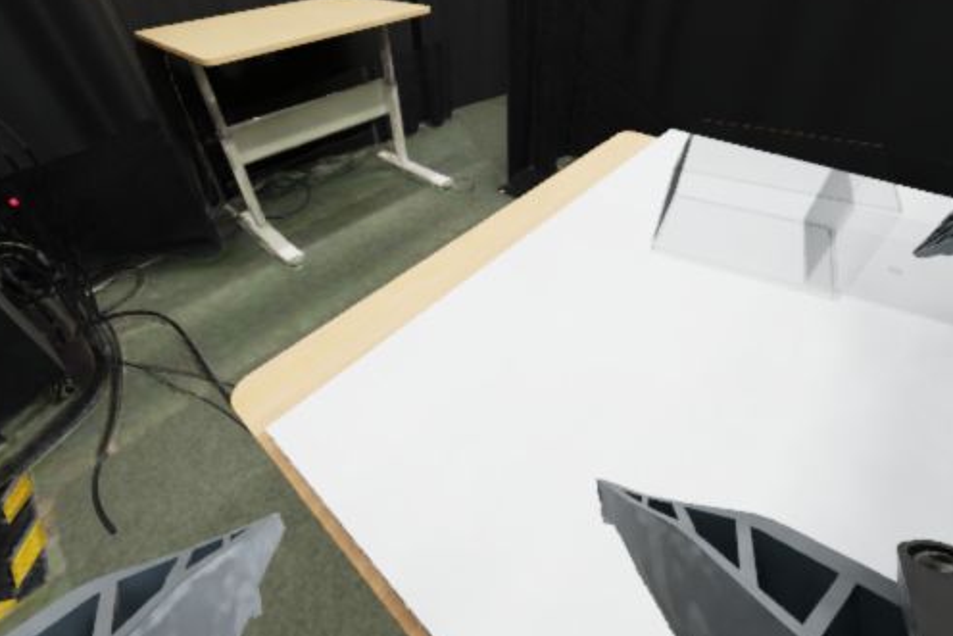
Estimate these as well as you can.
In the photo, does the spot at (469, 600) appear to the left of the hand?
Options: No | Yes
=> No
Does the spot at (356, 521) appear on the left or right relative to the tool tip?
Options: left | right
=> left
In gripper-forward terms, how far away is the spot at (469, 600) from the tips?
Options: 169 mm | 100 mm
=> 169 mm
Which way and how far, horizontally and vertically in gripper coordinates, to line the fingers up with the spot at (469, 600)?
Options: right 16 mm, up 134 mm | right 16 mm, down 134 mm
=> right 16 mm, down 134 mm
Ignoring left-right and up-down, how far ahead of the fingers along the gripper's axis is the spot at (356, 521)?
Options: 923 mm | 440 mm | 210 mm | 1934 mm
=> 210 mm
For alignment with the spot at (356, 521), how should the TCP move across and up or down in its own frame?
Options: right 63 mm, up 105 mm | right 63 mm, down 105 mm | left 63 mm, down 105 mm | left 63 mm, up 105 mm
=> left 63 mm, down 105 mm
